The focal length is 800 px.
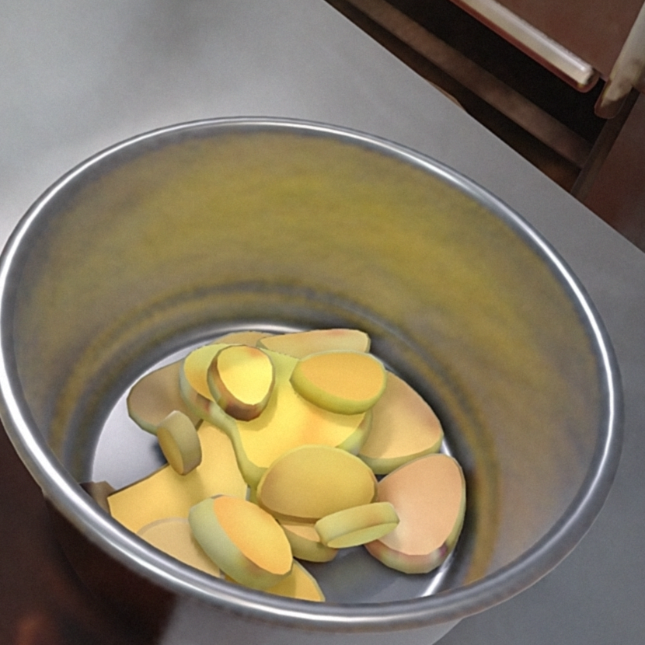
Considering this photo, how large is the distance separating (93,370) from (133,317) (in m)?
0.02

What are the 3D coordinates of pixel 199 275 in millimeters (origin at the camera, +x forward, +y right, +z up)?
(282, -43, 17)

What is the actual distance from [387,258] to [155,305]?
0.08 metres

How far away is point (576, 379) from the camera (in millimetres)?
217

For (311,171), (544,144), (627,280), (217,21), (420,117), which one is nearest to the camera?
(311,171)

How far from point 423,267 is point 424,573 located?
99 mm

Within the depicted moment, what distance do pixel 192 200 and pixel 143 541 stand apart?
0.13m

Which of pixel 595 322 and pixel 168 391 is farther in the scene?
pixel 168 391

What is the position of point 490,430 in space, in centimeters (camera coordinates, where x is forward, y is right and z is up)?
(26.6, 5.6, -3.6)

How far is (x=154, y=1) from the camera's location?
447 mm

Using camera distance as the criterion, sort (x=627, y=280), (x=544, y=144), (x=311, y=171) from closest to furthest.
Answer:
(x=311, y=171) → (x=627, y=280) → (x=544, y=144)

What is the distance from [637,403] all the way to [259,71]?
0.25m

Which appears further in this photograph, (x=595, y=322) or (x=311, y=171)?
(x=311, y=171)

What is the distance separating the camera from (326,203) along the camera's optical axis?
0.27 m

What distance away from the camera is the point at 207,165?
0.25 meters

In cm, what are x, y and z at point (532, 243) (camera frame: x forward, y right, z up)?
(23.4, 6.1, 2.3)

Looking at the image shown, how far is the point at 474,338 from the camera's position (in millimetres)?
267

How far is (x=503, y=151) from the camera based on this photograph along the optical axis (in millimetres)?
406

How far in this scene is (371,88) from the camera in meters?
0.42

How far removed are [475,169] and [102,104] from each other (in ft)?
0.59

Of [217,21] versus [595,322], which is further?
[217,21]

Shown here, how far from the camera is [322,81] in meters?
0.42

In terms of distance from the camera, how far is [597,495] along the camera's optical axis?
17.8 cm
